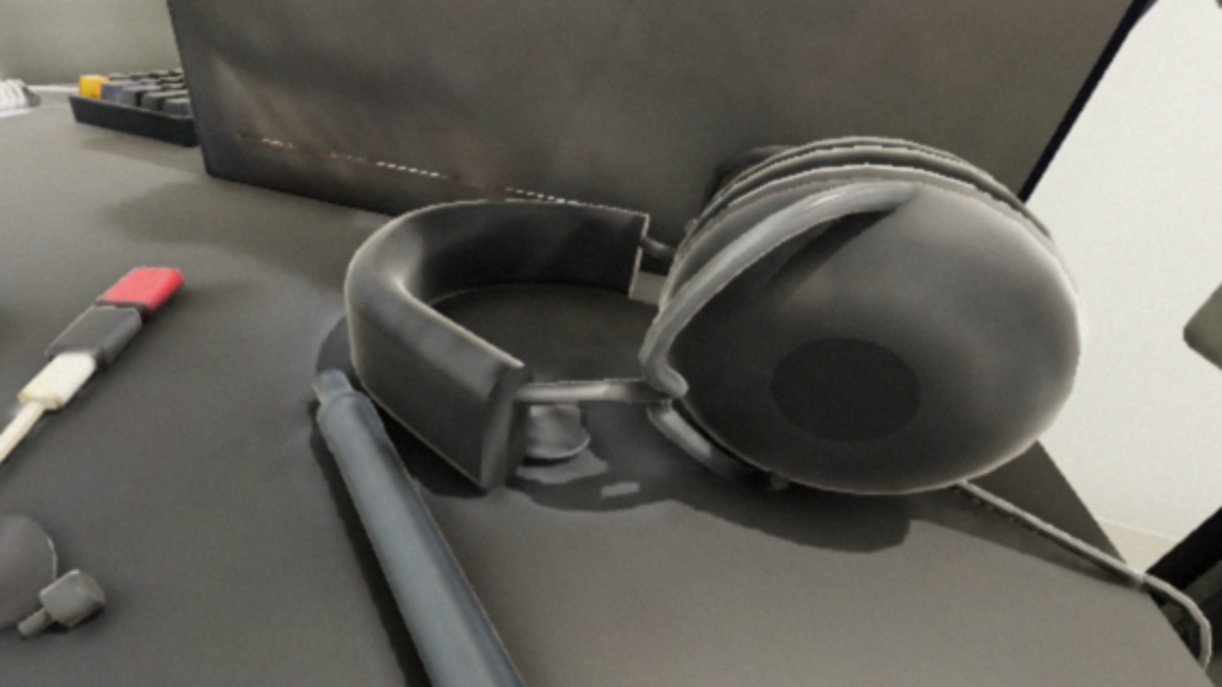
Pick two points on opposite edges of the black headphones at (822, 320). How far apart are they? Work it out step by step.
Physical size ≈ 17.7 cm
Endpoints: (359, 377), (1082, 289)
Size in pixels = √((1082 − 359)² + (377 − 289)²) = 728 px
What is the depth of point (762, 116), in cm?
24.6
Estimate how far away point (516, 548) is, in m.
0.141
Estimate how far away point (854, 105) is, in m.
0.235
